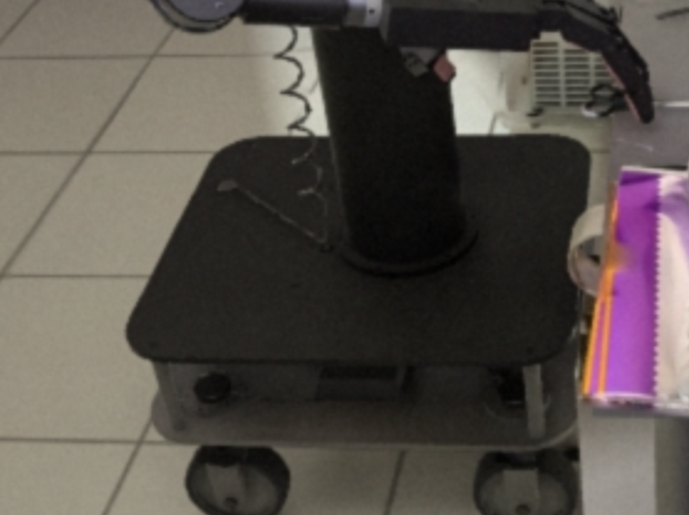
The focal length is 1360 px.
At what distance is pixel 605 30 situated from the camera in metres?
1.199

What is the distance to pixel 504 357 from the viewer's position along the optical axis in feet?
5.513

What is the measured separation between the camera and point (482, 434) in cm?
178.7

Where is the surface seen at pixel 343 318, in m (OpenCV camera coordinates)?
(-0.001, 0.079, 1.791)

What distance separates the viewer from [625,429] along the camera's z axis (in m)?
1.696

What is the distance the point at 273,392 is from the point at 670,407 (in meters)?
1.023

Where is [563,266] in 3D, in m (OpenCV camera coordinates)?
(0.294, 0.012, 1.809)

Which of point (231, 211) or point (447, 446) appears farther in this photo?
point (231, 211)

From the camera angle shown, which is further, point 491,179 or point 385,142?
point 491,179

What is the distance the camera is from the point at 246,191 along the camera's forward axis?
205.1 cm

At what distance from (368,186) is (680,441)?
0.784 meters

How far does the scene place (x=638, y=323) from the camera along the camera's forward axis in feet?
3.368

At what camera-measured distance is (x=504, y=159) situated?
203.9 centimetres

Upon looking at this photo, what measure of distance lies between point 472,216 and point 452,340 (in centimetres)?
25.7

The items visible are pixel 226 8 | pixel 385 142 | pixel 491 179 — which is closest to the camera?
pixel 226 8

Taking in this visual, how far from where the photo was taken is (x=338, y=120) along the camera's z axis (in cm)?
174.5

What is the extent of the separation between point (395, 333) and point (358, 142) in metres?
0.249

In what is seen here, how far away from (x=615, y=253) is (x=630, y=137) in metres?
0.198

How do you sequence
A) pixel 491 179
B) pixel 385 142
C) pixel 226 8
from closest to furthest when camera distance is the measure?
pixel 226 8, pixel 385 142, pixel 491 179

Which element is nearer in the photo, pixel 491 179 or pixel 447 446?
pixel 447 446

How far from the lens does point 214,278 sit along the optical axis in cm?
190.3

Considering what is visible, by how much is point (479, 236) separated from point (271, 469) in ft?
1.475

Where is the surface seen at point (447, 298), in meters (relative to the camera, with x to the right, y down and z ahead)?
(0.135, 0.054, 1.792)
